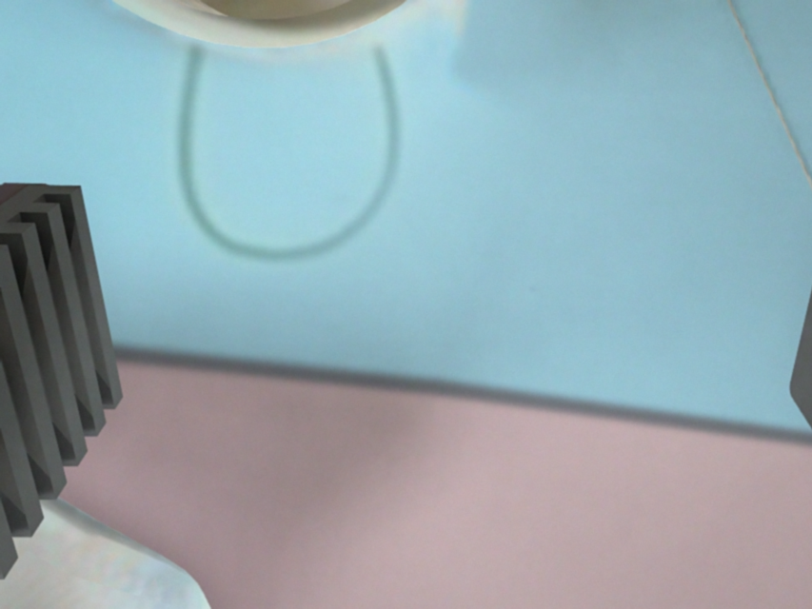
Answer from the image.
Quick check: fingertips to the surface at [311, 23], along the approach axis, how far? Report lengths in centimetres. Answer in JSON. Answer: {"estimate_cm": 6.5}
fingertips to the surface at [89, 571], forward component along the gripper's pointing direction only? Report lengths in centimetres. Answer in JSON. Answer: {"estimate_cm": 1.4}
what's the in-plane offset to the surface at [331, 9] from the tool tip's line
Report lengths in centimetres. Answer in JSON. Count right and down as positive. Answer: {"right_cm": -1.9, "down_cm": -1.5}
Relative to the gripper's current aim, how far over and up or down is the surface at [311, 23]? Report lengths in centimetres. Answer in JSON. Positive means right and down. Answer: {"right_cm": -2.2, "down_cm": -1.3}
